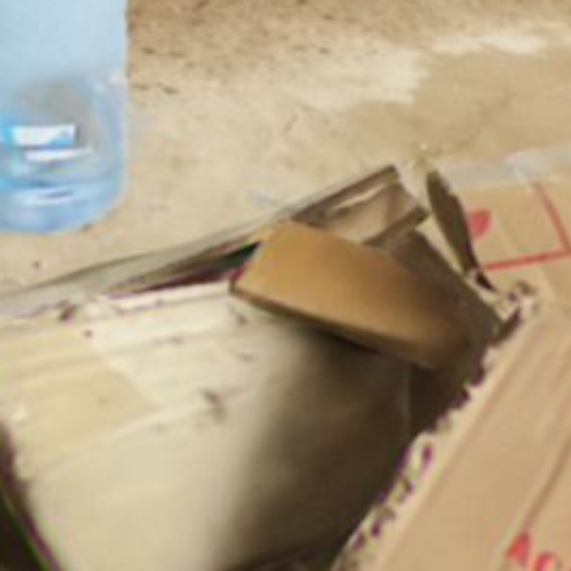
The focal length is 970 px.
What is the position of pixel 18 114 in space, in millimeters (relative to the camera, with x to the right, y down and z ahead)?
(-317, -206, 1219)

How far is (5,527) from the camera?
0.992 feet

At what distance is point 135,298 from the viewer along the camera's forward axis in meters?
0.335

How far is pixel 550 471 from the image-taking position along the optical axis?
265 millimetres

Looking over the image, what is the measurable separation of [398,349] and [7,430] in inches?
4.76

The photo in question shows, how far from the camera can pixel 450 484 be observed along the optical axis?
25.3 cm

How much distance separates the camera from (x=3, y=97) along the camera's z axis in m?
1.213

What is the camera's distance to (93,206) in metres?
1.331

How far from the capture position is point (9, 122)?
4.023ft

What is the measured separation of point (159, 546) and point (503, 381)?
10.7 cm

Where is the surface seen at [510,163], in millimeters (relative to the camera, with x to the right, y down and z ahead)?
(82, -45, 347)

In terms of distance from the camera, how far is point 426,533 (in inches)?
9.49

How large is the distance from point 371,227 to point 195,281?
0.246 feet

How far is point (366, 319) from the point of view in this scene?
1.083 ft

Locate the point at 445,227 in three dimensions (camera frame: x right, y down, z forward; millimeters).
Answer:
(55, -20, 324)
